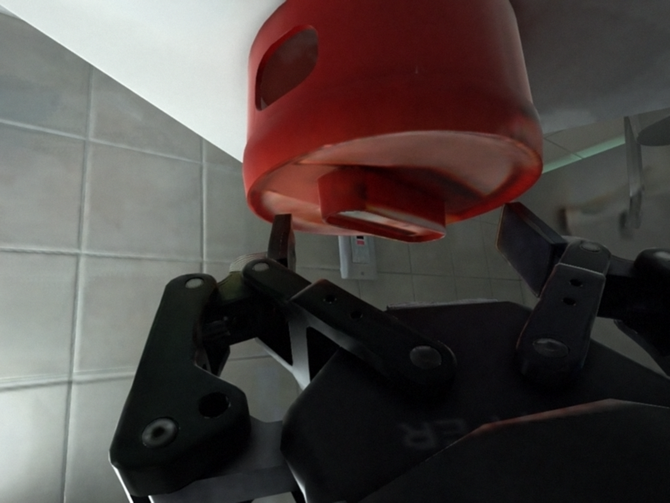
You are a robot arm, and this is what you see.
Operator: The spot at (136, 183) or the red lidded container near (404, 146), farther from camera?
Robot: the spot at (136, 183)
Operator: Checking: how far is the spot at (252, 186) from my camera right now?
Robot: about 14.6 centimetres
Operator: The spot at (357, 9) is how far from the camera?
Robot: about 12.3 centimetres
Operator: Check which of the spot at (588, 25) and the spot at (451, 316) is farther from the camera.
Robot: the spot at (588, 25)
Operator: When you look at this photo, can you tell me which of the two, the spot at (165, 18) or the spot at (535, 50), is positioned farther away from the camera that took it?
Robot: the spot at (535, 50)
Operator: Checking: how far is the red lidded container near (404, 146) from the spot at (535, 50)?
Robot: about 9.6 centimetres
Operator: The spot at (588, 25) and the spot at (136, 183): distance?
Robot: about 38.6 centimetres
